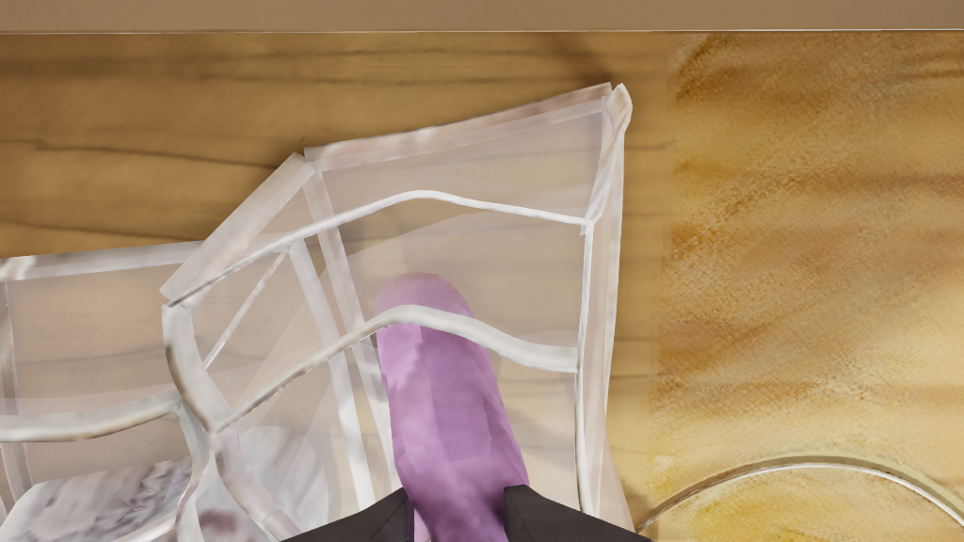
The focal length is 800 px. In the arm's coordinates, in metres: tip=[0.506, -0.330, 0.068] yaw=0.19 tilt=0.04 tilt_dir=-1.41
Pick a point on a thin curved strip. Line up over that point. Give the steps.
Thin curved strip: pixel (901, 482)
Spot straight below the gripper: (457, 493)
Gap right in the picture: about 0.149 m
Gap up in the picture: about -0.036 m
Picture right, in the arm's axes = (cos(yaw), sin(yaw)) = (cos(0.19), sin(0.19)) = (0.982, 0.189)
Picture up, in the arm's axes = (-sin(yaw), cos(yaw)) = (-0.189, 0.982)
Move = gap right * picture right + gap up * picture up = 0.149 * (0.982, 0.189) + (-0.036) * (-0.189, 0.982) = (0.153, -0.007) m
Target = tip + move = (0.506, -0.330) + (0.153, -0.007) = (0.659, -0.337) m
Length of the move = sqrt(0.153^2 + (-0.007)^2) = 0.153 m
Lined up before the move (within 0.02 m)? 0.153 >= 0.02, so no
